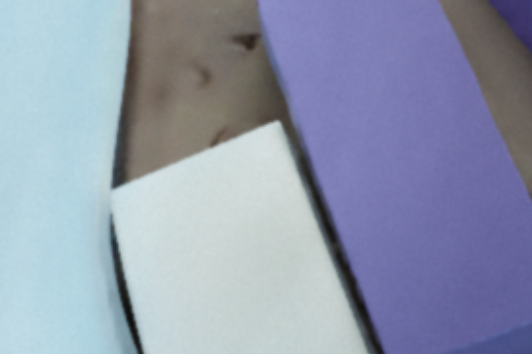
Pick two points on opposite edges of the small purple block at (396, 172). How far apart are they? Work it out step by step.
Real span ≈ 9.9 cm
Edge pixels: (324, 204), (496, 128)
Span in the image = √((496 − 324)² + (204 − 128)²) = 188 px
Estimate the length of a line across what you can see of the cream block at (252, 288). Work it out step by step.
Real span ≈ 10.3 cm
Edge pixels: (139, 335), (335, 255)
Span in the image = √((335 − 139)² + (335 − 255)²) = 212 px
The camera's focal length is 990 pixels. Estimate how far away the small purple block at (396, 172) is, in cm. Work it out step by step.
Distance = focal length × real span / span in the image = 990 × 9.9 / 188 = 52.1 cm
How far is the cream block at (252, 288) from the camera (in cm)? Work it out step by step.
Distance = focal length × real span / span in the image = 990 × 10.3 / 212 = 48.1 cm
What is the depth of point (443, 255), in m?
0.487
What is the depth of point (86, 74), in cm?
54.1
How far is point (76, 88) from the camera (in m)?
0.533
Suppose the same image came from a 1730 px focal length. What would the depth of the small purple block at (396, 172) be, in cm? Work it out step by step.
Distance = focal length × real span / span in the image = 1730 × 9.9 / 188 = 91.1 cm
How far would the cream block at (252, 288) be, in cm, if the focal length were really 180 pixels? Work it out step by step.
Distance = focal length × real span / span in the image = 180 × 10.3 / 212 = 8.7 cm
